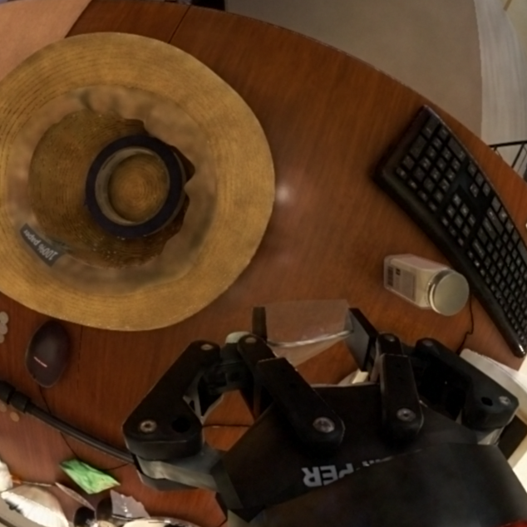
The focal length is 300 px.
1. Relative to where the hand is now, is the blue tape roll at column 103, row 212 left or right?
Looks like left.
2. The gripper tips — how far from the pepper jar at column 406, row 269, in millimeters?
About 176 mm from the pepper jar at column 406, row 269.
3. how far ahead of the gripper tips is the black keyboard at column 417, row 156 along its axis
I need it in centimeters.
Roughly 15.9 cm.
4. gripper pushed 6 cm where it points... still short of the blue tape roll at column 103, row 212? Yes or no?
yes
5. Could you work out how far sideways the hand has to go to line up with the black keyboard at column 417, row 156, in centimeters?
16.2 cm to the right.
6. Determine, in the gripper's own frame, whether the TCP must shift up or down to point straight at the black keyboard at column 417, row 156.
Go up.
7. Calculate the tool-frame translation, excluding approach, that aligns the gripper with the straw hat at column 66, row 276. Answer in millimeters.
You'd move 186 mm to the left and 16 mm up.
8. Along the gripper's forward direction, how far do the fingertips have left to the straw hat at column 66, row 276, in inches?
About 2.1 in.
